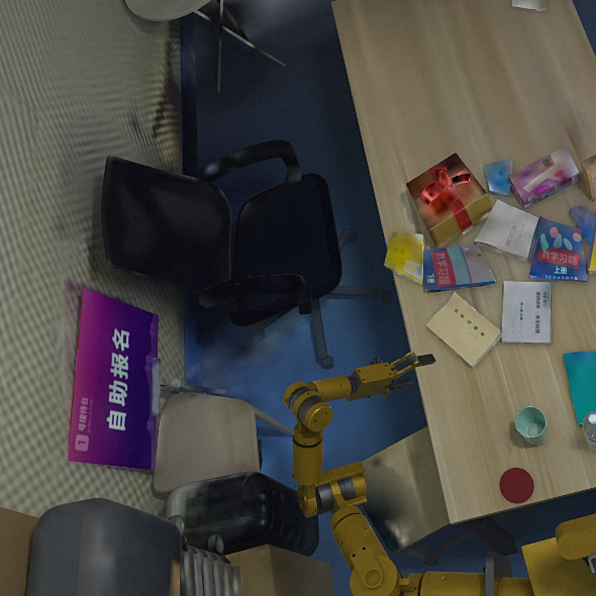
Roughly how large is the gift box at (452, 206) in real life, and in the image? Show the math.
Actual size ≈ 23.3 cm
Edges: (428, 168), (468, 231)
Apparent size = √((468 − 428)² + (231 − 168)²) = 75 px
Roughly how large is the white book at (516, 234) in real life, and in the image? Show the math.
Actual size ≈ 16.6 cm
Edges: (486, 221), (534, 242)
Apparent size = √((534 − 486)² + (242 − 221)²) = 52 px
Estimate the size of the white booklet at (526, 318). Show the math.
Actual size ≈ 19.0 cm
Edges: (526, 281), (526, 344)
Apparent size = 344 − 281 = 63 px
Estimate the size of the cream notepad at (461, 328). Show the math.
Actual size ≈ 19.6 cm
Edges: (440, 310), (488, 351)
Apparent size = √((488 − 440)² + (351 − 310)²) = 63 px
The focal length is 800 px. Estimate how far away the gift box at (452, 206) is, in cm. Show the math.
Distance from the camera = focal length × actual size ÷ apparent size = 800 × 23.3 ÷ 75 = 248.5 cm
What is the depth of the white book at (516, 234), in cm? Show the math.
Distance from the camera = focal length × actual size ÷ apparent size = 800 × 16.6 ÷ 52 = 255.4 cm
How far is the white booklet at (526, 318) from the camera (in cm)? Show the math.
Distance from the camera = focal length × actual size ÷ apparent size = 800 × 19.0 ÷ 63 = 241.3 cm
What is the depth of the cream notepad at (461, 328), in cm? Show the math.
Distance from the camera = focal length × actual size ÷ apparent size = 800 × 19.6 ÷ 63 = 248.9 cm
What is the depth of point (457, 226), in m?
2.496
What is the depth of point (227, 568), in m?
2.397
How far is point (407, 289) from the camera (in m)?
2.519
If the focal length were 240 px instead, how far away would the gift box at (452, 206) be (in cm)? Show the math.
Distance from the camera = focal length × actual size ÷ apparent size = 240 × 23.3 ÷ 75 = 74.6 cm
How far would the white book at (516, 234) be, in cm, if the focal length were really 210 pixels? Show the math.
Distance from the camera = focal length × actual size ÷ apparent size = 210 × 16.6 ÷ 52 = 67.0 cm
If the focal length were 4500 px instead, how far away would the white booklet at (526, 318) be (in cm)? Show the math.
Distance from the camera = focal length × actual size ÷ apparent size = 4500 × 19.0 ÷ 63 = 1357.1 cm
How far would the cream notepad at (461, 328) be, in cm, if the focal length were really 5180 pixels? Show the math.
Distance from the camera = focal length × actual size ÷ apparent size = 5180 × 19.6 ÷ 63 = 1611.6 cm
